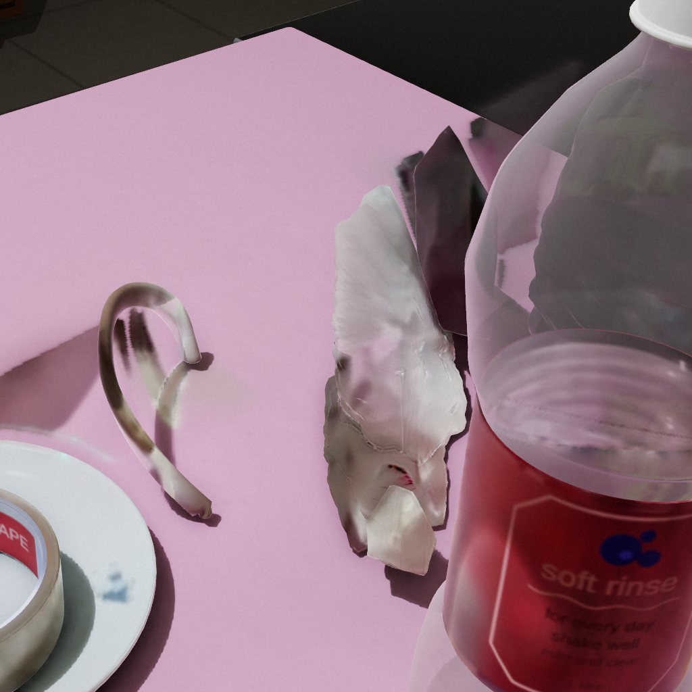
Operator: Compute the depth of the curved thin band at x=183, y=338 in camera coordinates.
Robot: 56.7cm
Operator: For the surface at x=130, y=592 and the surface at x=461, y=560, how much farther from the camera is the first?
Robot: 9.9cm
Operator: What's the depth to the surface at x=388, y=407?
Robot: 52.7cm
